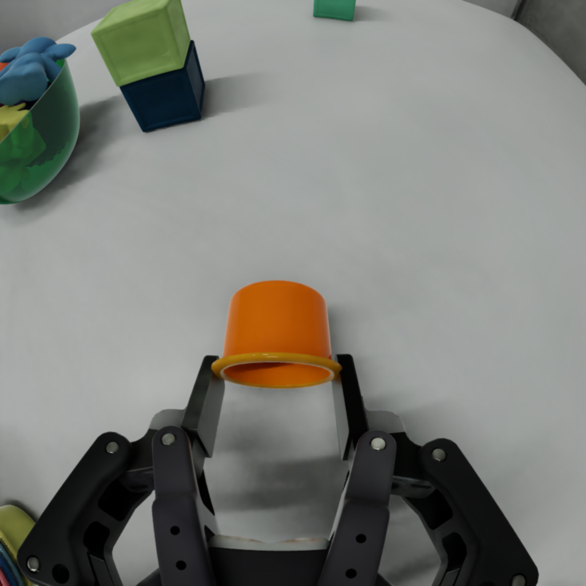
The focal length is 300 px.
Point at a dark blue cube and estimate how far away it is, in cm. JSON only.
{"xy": [153, 103], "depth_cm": 18.2}
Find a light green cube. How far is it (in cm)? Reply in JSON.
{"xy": [134, 35], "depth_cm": 11.9}
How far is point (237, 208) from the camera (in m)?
0.18
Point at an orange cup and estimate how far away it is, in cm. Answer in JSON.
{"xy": [281, 348], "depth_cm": 9.5}
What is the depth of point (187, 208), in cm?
18.5
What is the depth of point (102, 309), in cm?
16.5
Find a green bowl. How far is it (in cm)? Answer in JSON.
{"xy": [39, 159], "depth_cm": 15.2}
